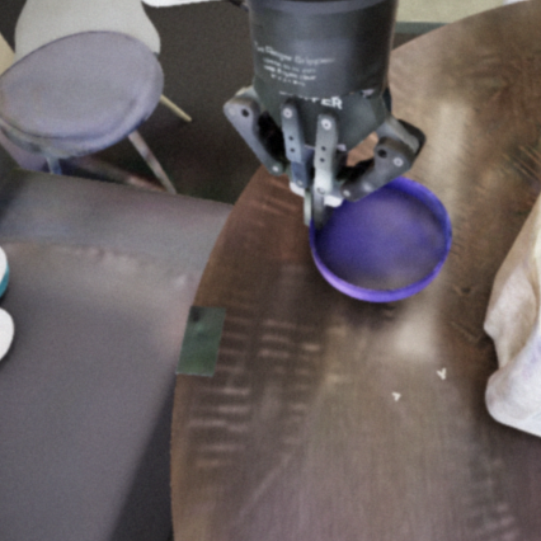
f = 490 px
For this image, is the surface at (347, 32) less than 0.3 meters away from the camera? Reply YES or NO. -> YES
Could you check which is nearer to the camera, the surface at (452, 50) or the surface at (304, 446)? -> I'd say the surface at (304, 446).
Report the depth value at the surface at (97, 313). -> It's 1.139 meters away.
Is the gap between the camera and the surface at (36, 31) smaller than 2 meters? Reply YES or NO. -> YES
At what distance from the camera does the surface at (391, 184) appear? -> The surface at (391, 184) sits about 0.368 meters away.
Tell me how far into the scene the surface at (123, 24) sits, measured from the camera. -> It's roughly 1.589 meters from the lens.
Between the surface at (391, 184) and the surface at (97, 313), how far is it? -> Best guess: 0.926 meters.
